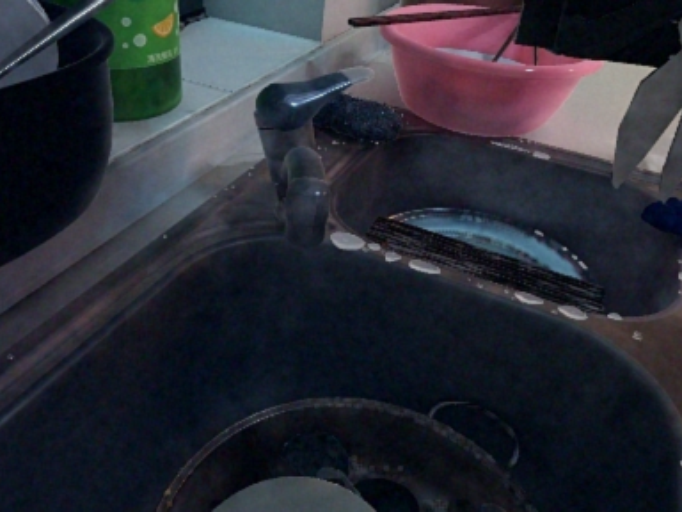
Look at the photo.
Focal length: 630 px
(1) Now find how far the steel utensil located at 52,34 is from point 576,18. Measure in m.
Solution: 0.33 metres
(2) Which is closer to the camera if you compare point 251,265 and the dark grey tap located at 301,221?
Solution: the dark grey tap located at 301,221
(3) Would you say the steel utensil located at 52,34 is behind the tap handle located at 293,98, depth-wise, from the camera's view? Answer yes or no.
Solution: no
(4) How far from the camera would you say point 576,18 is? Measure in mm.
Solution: 280 millimetres
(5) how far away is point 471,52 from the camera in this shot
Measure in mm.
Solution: 899 millimetres
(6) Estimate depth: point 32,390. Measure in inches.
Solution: 15 inches
